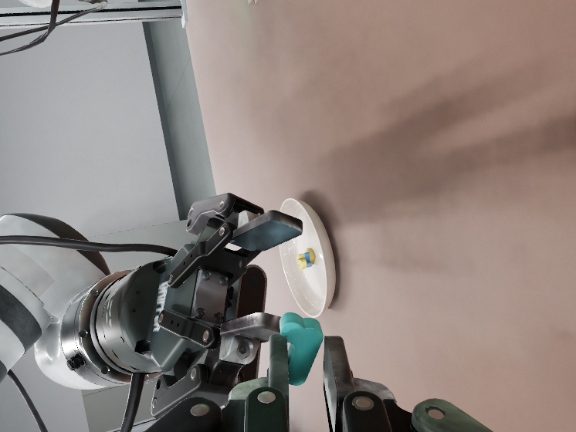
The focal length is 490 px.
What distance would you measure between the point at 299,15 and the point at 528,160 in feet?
1.451

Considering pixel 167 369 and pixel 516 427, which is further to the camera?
pixel 516 427

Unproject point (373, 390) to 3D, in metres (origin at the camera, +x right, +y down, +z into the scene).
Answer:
(0.027, 0.055, 0.153)

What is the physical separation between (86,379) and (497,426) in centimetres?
37.2

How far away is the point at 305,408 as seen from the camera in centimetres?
101.3

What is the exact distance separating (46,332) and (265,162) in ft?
1.983

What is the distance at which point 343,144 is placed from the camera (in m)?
0.645

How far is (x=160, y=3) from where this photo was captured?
53.94 inches

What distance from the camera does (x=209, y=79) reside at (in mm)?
1273

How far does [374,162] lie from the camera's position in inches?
22.92

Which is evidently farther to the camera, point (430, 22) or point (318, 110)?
point (318, 110)

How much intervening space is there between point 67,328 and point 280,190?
1.902 ft

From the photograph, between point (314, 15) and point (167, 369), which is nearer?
point (167, 369)

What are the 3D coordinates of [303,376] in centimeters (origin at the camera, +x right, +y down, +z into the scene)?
(0.6, 6.1, 18.6)

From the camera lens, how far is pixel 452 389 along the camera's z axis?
517 mm

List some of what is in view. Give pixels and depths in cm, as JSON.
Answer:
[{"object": "teal letter", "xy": [299, 350], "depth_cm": 18.3}]

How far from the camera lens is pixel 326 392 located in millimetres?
181

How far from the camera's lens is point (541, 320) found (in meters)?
0.389
